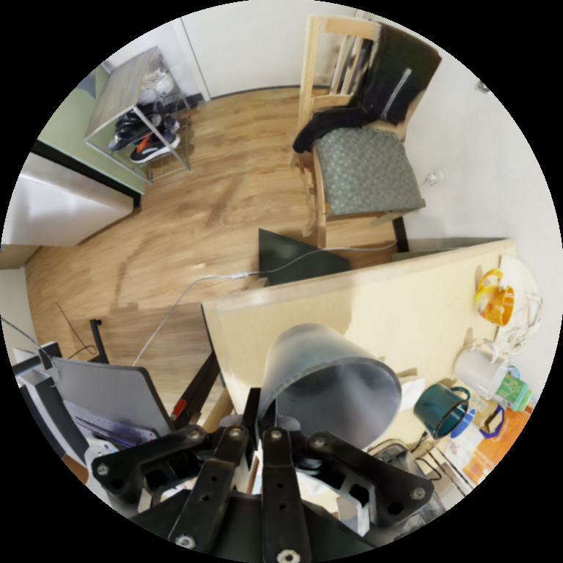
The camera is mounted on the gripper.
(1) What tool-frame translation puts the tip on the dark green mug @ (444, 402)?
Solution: Right by 33 cm, down by 17 cm, forward by 11 cm
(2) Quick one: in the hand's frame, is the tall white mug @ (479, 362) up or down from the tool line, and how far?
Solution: Down by 9 cm
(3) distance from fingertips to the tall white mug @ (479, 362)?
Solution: 44 cm
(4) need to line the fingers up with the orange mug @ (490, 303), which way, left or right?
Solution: Right
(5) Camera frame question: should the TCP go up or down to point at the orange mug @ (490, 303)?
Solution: Up
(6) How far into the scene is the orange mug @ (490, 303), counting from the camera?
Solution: 23 cm
